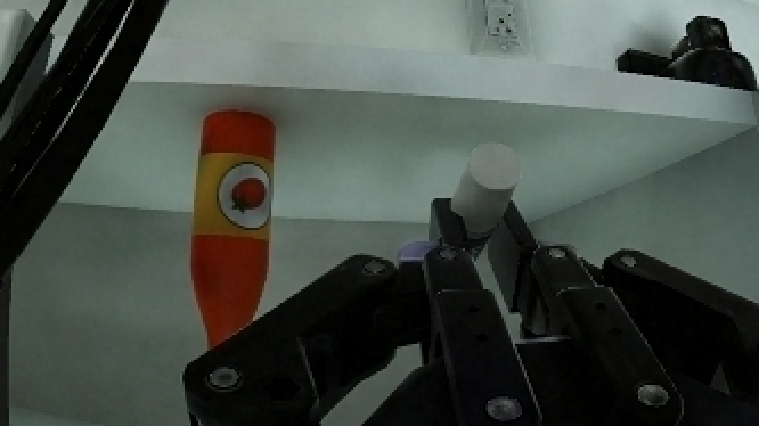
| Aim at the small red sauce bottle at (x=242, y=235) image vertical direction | Down |
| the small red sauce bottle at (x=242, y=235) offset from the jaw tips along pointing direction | 0.6 inches |
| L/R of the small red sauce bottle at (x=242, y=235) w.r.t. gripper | Left |
